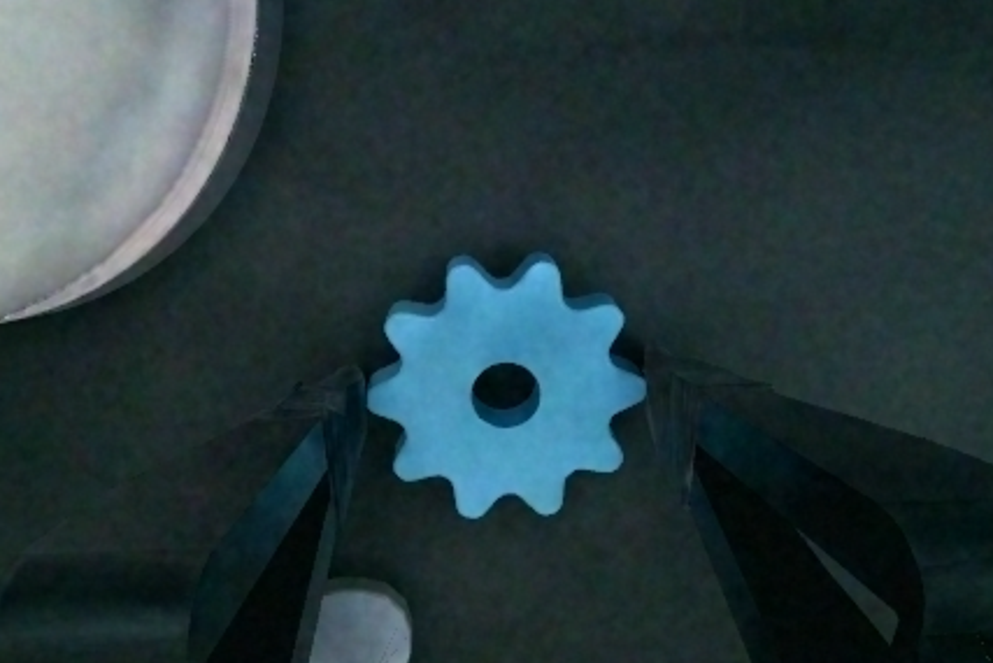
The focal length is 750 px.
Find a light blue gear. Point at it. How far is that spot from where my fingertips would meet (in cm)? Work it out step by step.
Where the fingertips would meet: at (499, 368), depth ~ 14.8 cm
Light blue gear: at (475, 315), depth ~ 14.0 cm
Forward = object depth - fingertip depth = 14.0 - 14.8 = -0.8 cm
Right of the fingertips ~ -0.5 cm
Down from the fingertips ~ -1.1 cm
Distance = sqrt(forward**2 + right**2 + down**2) = sqrt((-0.8)**2 + (-0.5)**2 + (-1.1)**2) = 1.4 cm
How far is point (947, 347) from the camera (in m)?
0.154
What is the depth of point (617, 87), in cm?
14.1
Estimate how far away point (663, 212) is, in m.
0.146
